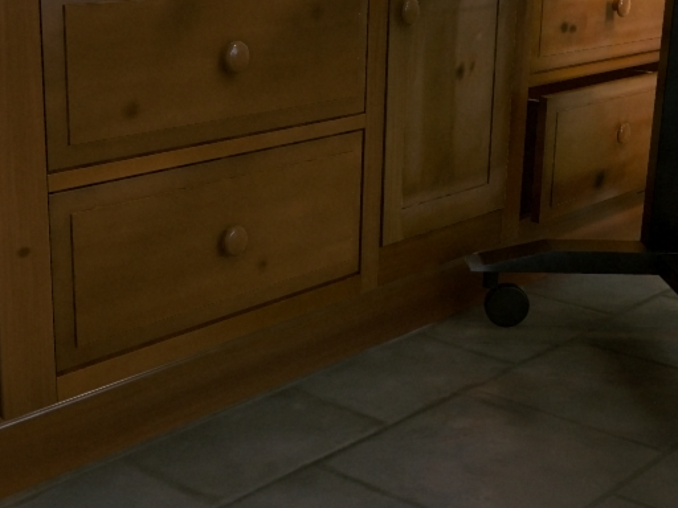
Q1. What's the distance from my viewpoint to the cabinet door at (448, 31)? Roughly is fine. Reply in plain English.
A1. Estimated at 2.0 m.

Q2. Of the two, the dresser drawer at (632, 16) and pixel (409, 241), which one is farther back? Reply in plain English.
A2. The dresser drawer at (632, 16) lies farther out.

Q3. At what distance from the camera does pixel (303, 266) appear? Roughly is fine. Reply in plain English.
A3. 1.8 m from the camera.

Q4. Which sits further from the lens, pixel (270, 242) or pixel (452, 271)? Reply in plain English.
A4. That would be pixel (452, 271).

Q5. what depth is pixel (119, 70) at
Roughly is fine. Reply in plain English.
A5. It's 1.5 m away.

Q6. Checking: how far is pixel (629, 480) from my camera right now? Roughly is fine. Reply in plain English.
A6. It's about 1.5 m away.

